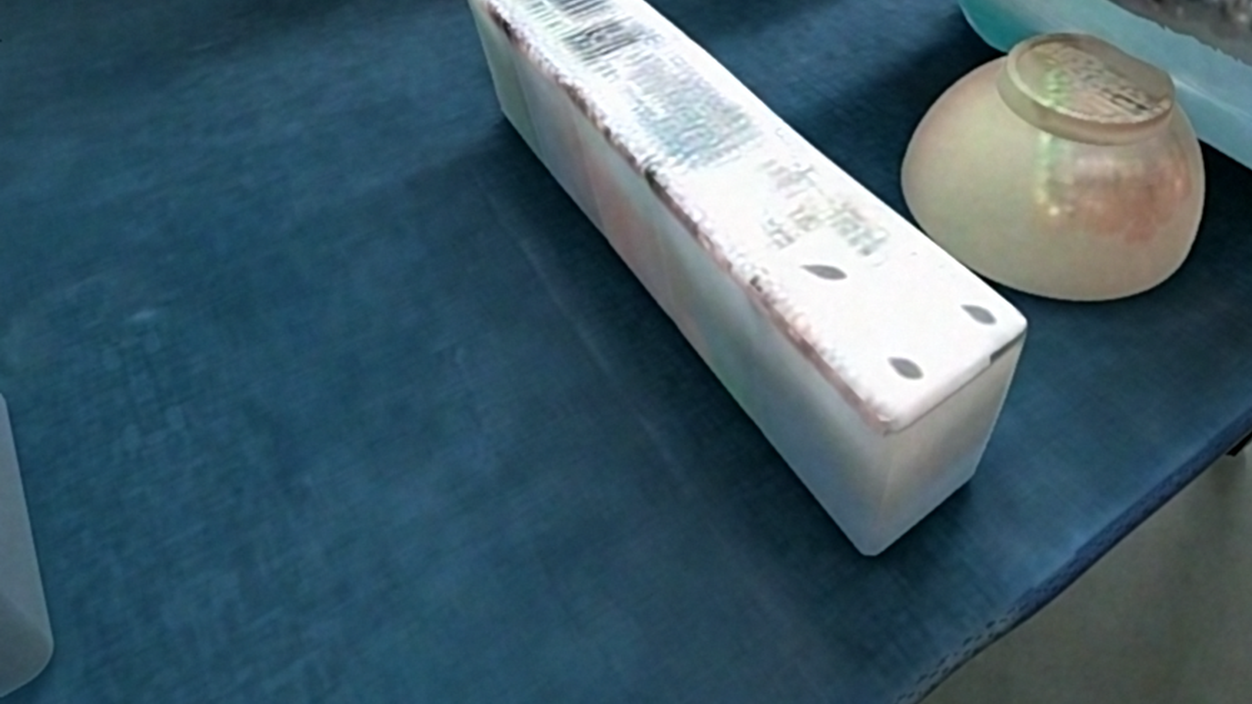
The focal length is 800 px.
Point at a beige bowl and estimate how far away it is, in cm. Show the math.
Pixel: (995, 169)
Endpoints: (934, 103), (1196, 234)
Size in pixels = √((1196 - 934)² + (234 - 103)²) = 293 px
Real size ≈ 10.7 cm
Distance = focal length · real size / size in pixels = 800 · 10.7 / 293 = 29.2 cm
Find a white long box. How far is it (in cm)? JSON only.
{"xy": [836, 301], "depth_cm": 19.2}
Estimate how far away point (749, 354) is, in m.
0.227
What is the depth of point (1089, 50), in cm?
29.8
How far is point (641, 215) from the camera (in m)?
0.252
